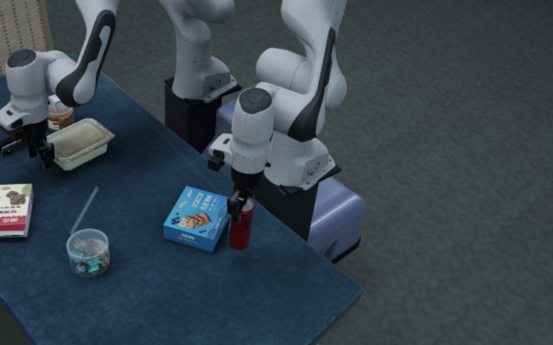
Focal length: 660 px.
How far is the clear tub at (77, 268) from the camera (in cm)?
151.3
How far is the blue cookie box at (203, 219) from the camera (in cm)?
175.2
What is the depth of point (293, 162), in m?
1.871
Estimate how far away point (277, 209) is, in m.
1.960
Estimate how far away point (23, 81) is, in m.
1.612
